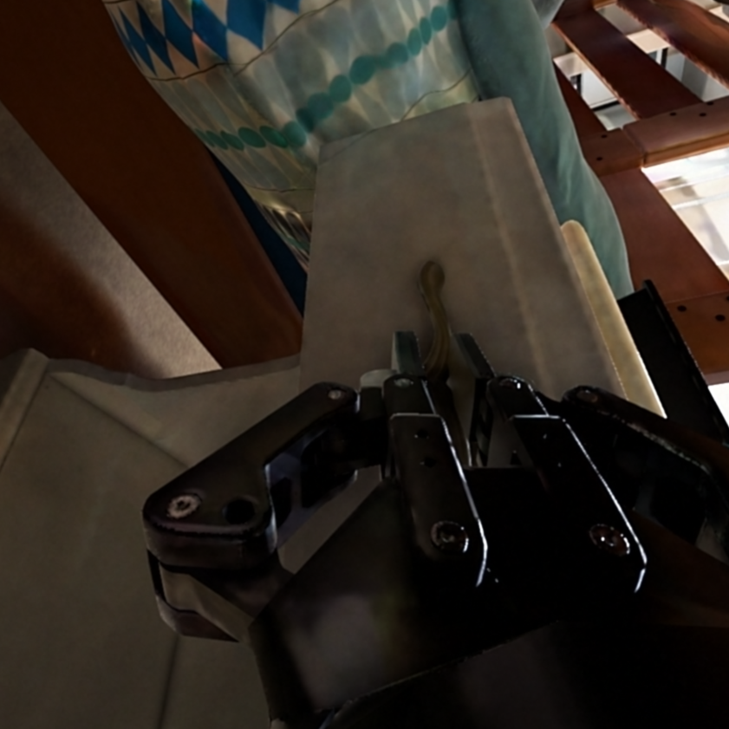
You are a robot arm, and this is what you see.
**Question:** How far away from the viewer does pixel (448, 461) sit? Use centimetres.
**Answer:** Approx. 9.4 cm

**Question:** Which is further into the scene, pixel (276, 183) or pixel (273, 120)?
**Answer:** Pixel (276, 183)

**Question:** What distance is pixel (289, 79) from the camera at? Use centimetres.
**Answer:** Approx. 30.6 cm

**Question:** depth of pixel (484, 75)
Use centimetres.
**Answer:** Approx. 38.4 cm

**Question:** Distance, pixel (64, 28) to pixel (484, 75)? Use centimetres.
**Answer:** Approx. 32.6 cm

